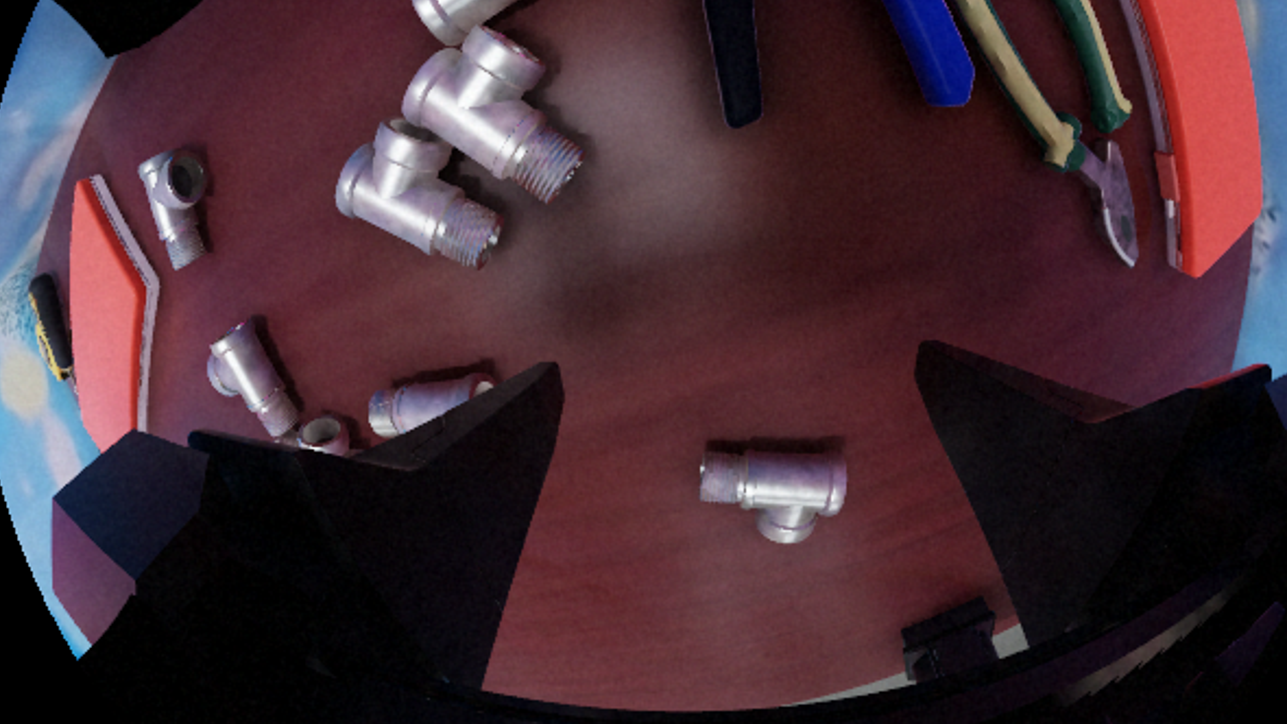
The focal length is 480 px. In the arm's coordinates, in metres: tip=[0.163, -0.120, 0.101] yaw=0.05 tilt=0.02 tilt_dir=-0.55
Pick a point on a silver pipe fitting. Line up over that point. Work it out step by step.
Silver pipe fitting: at (797, 487)
Going straight down, the gripper lands at: (726, 294)
Gap right in the image ≈ 0.023 m
Gap up in the image ≈ -0.068 m
Image right, in the arm's axes = (cos(yaw), sin(yaw)) = (cos(0.05), sin(0.05)) = (0.999, 0.050)
Image up, in the arm's axes = (-sin(yaw), cos(yaw)) = (-0.050, 0.999)
Move = gap right × image right + gap up × image up = 0.023 × (0.999, 0.050) + (-0.068) × (-0.050, 0.999) = (0.026, -0.067) m
New position = tip + move = (0.163, -0.120) + (0.026, -0.067) = (0.189, -0.187) m
Length of the move = √(0.026² + (-0.067)²) = 0.072 m
Lined up before moving (within 0.02 m)? 0.072 ≥ 0.02, so no
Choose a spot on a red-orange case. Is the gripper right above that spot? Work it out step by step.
Red-orange case: at (1211, 201)
Going straight down, the gripper lands at: (726, 294)
Gap right in the image ≈ 0.224 m
Gap up in the image ≈ 0.039 m
Image right, in the arm's axes = (cos(yaw), sin(yaw)) = (cos(0.05), sin(0.05)) = (0.999, 0.050)
Image up, in the arm's axes = (-sin(yaw), cos(yaw)) = (-0.050, 0.999)
Move = gap right × image right + gap up × image up = 0.224 × (0.999, 0.050) + 0.039 × (-0.050, 0.999) = (0.222, 0.050) m
New position = tip + move = (0.163, -0.120) + (0.222, 0.050) = (0.385, -0.070) m
Length of the move = √(0.222² + 0.050²) = 0.228 m
Lined up (within 0.02 m)? 0.228 ≥ 0.02, so no
